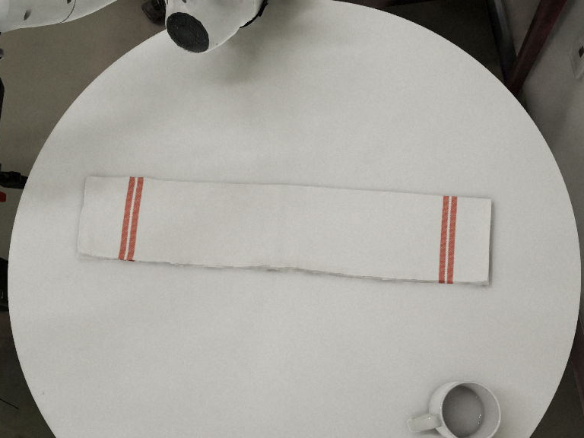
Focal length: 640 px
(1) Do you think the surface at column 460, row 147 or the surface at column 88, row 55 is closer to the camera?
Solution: surface at column 460, row 147
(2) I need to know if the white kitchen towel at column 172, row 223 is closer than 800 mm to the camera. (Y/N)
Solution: N
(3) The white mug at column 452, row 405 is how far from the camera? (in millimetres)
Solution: 933
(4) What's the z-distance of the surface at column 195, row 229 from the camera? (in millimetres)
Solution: 1030
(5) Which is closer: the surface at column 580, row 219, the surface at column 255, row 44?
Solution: surface at column 255, row 44
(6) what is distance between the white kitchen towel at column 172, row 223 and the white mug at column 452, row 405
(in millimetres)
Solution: 515
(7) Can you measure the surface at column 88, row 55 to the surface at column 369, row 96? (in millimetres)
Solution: 1216
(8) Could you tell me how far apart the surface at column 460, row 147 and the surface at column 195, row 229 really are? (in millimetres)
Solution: 455
